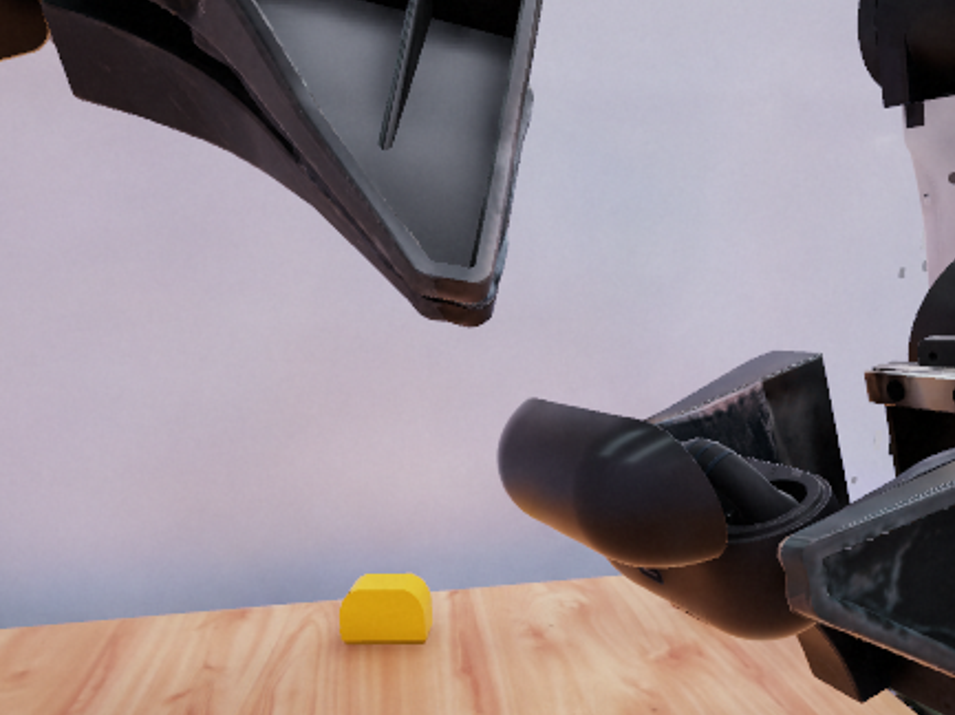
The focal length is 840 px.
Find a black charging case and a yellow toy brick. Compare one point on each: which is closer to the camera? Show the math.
Black charging case: pixel (627, 462), depth ≈ 12.0 cm
Yellow toy brick: pixel (389, 619), depth ≈ 59.3 cm
Compare the depths: 12.0 < 59.3
Closer: black charging case
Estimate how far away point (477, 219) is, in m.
0.145
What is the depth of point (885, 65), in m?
0.405
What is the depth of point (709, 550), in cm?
12.1
